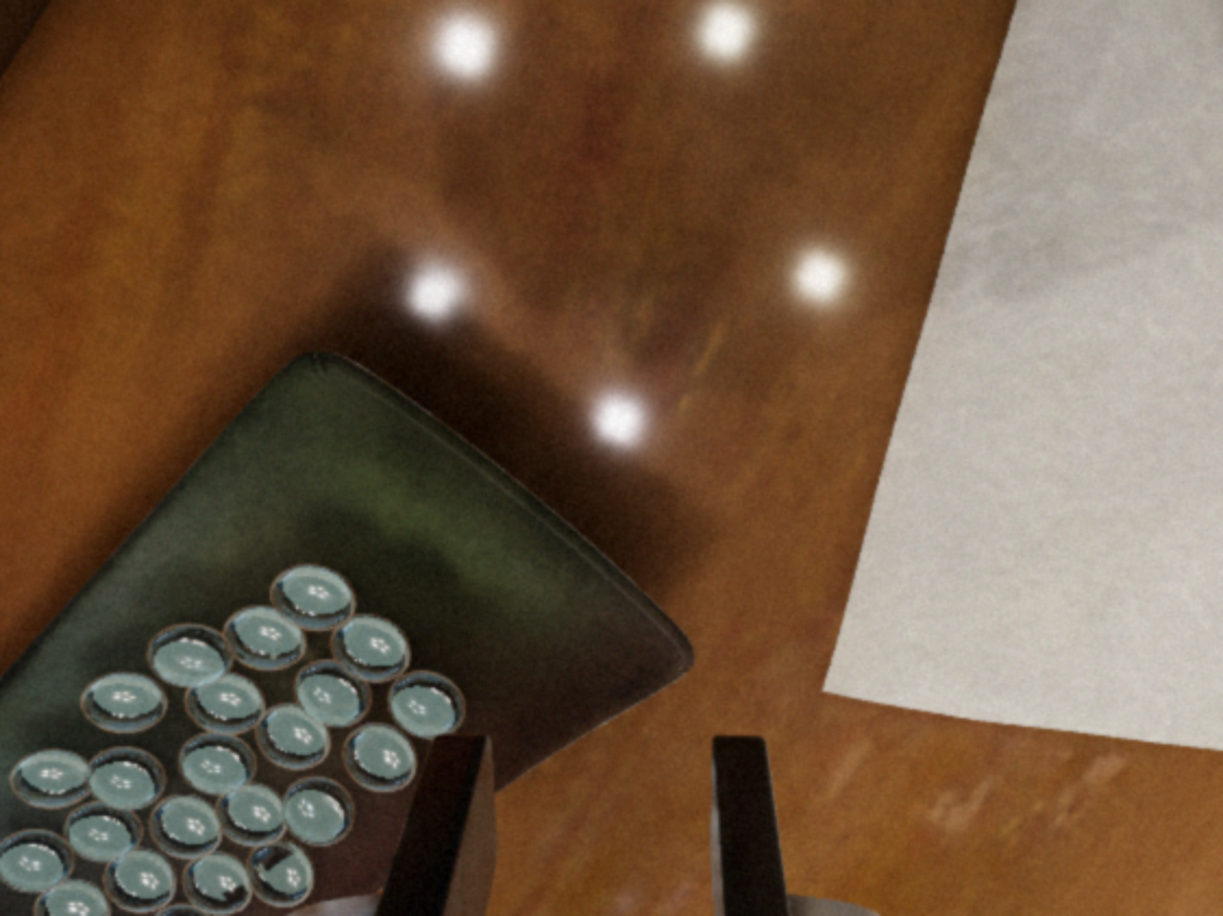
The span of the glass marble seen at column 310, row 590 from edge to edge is 2 centimetres.
